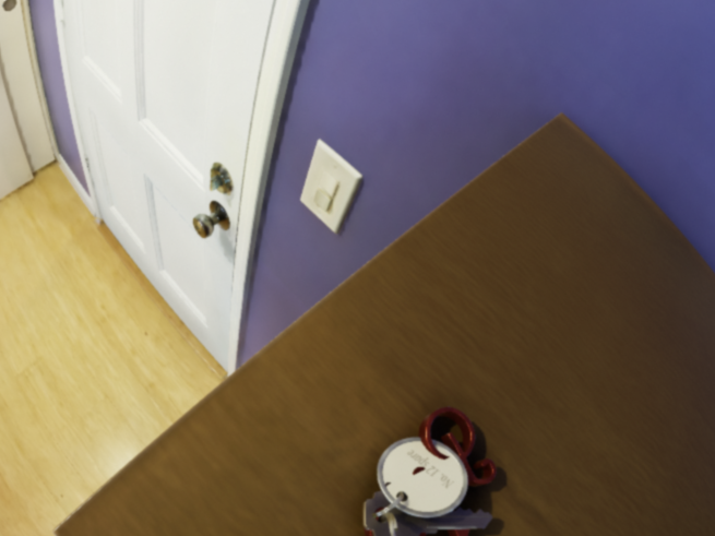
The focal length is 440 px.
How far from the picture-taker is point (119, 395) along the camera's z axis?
141.5cm

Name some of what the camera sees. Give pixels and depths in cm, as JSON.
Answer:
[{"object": "keys", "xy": [428, 474], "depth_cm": 13.2}]

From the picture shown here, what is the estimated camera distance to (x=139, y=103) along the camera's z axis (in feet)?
2.885

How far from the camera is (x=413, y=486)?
0.127 m

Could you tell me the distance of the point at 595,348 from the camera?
0.195 meters

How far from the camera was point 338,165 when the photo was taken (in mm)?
554

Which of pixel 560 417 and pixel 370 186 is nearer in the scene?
pixel 560 417

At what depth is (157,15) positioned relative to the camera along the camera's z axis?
0.667 metres

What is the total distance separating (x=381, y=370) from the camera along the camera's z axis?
0.157m

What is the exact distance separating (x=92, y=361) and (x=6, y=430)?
461mm

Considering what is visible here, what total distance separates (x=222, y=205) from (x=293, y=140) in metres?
0.308

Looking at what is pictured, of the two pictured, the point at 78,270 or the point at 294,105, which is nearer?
the point at 294,105

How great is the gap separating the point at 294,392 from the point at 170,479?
51 millimetres

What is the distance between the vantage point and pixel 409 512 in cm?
11.9

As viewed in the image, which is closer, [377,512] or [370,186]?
[377,512]

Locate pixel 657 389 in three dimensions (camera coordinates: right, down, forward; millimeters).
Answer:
(166, 64, 195)

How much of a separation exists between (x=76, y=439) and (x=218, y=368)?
2.043ft

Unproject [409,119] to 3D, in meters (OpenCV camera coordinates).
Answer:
(0.055, -0.161, 0.452)
